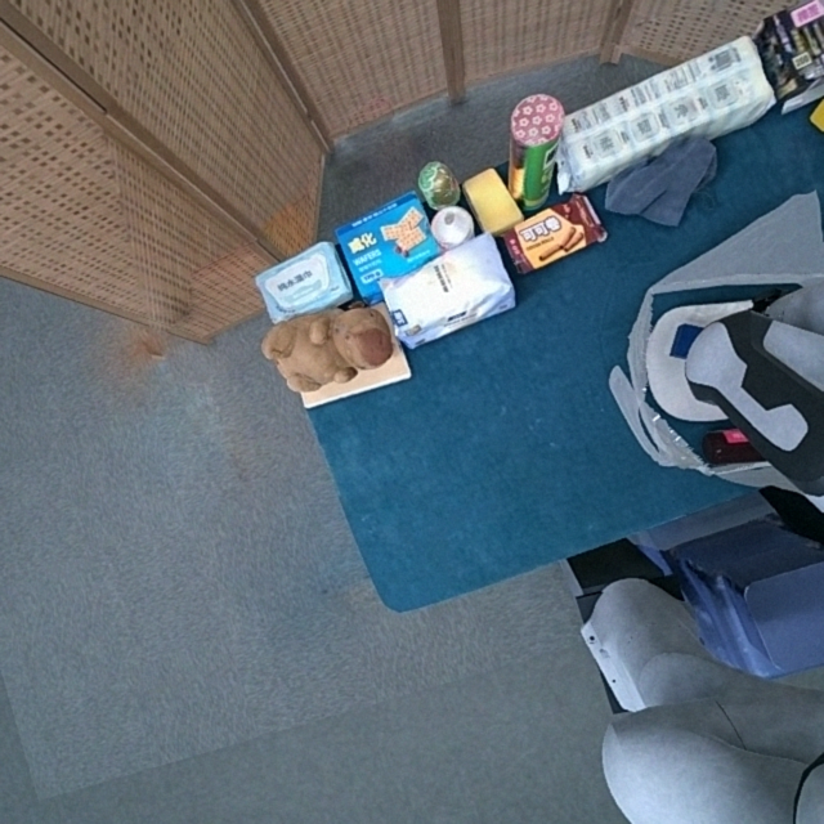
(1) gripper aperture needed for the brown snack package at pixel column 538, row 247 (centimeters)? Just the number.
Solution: 8.7
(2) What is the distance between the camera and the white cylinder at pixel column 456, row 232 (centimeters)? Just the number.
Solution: 79.5
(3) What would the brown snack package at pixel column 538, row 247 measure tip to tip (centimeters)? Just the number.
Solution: 16.1
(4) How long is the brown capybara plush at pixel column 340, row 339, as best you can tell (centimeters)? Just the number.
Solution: 20.9
